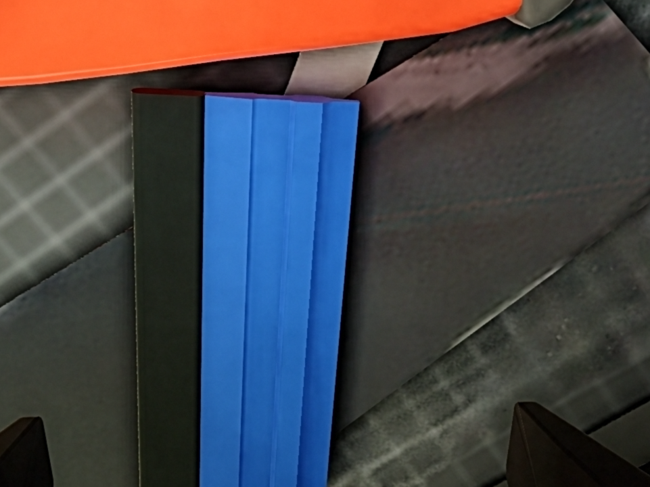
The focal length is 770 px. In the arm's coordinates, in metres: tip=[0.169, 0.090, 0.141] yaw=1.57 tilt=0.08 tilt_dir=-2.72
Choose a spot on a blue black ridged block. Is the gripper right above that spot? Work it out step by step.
Blue black ridged block: pixel (242, 381)
Spot straight below the gripper: (286, 292)
Gap right in the picture ≈ -0.010 m
Gap up in the picture ≈ -0.021 m
Picture right, in the arm's axes = (cos(yaw), sin(yaw)) = (cos(1.57), sin(1.57)) = (0.001, 1.000)
Picture up, in the arm's axes = (-sin(yaw), cos(yaw)) = (-1.000, 0.001)
Move = gap right × picture right + gap up × picture up = -0.010 × (0.001, 1.000) + (-0.021) × (-1.000, 0.001) = (0.021, -0.010) m
Target = tip + move = (0.169, 0.090) + (0.021, -0.010) = (0.190, 0.080) m
Distance to move = √(0.021² + (-0.010)²) = 0.023 m
Lined up (within 0.02 m)? 0.023 ≥ 0.02, so no
